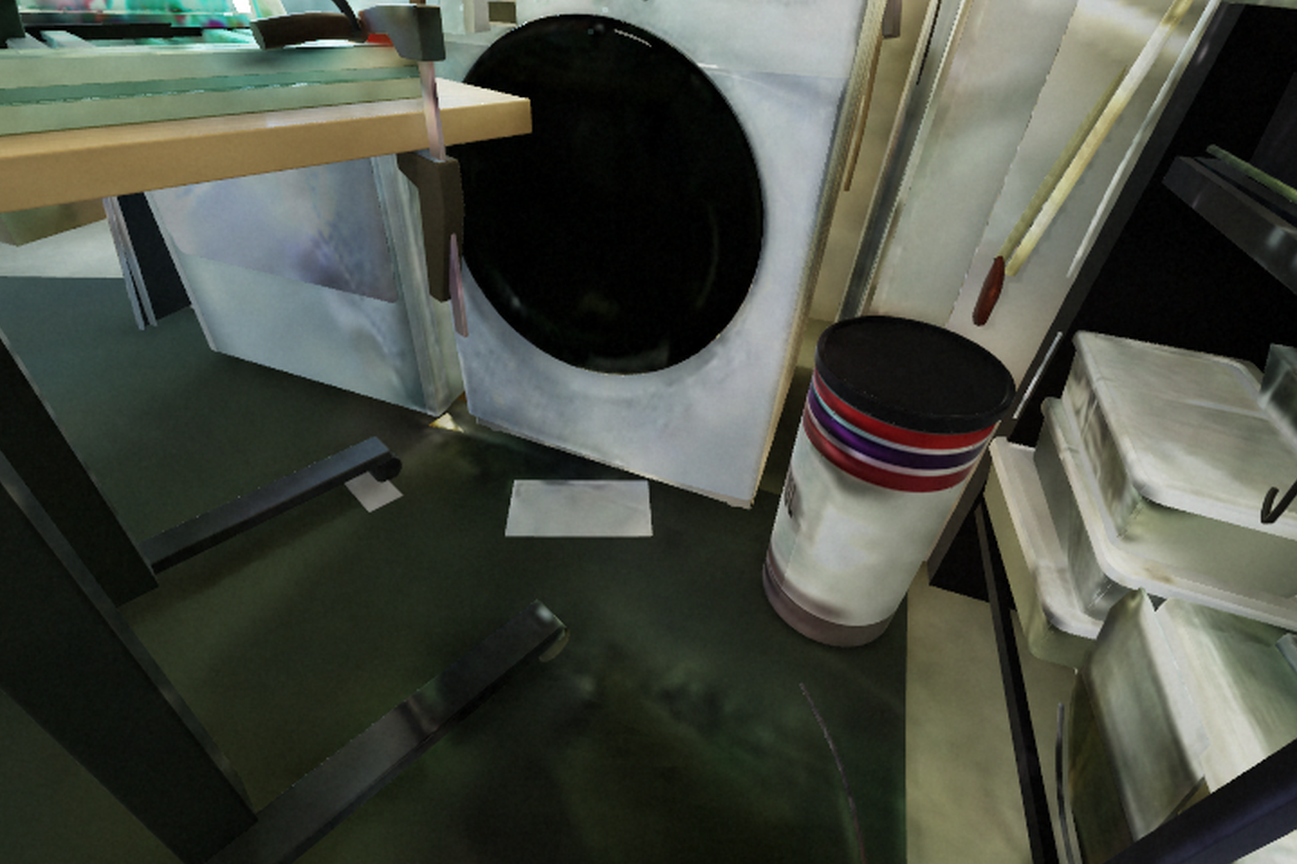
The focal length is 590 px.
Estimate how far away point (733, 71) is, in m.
0.76
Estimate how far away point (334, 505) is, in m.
1.23
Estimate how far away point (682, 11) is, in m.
0.75
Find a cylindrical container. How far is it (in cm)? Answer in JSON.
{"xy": [852, 500], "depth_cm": 82.9}
